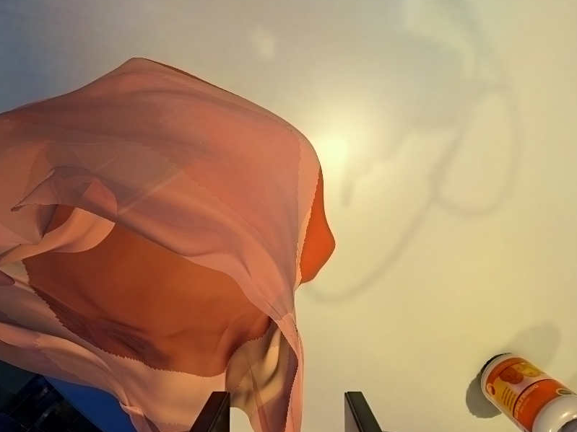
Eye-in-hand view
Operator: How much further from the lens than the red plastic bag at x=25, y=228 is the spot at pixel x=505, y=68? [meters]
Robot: 0.163
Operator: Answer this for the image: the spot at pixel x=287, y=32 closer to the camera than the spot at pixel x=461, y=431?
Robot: Yes.
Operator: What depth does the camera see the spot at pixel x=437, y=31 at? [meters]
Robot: 0.263
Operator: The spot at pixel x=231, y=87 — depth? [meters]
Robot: 0.251
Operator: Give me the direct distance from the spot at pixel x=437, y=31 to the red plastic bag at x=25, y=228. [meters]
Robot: 0.305
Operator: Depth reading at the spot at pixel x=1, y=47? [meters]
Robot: 0.230
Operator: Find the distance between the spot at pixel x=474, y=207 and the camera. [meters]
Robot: 0.288
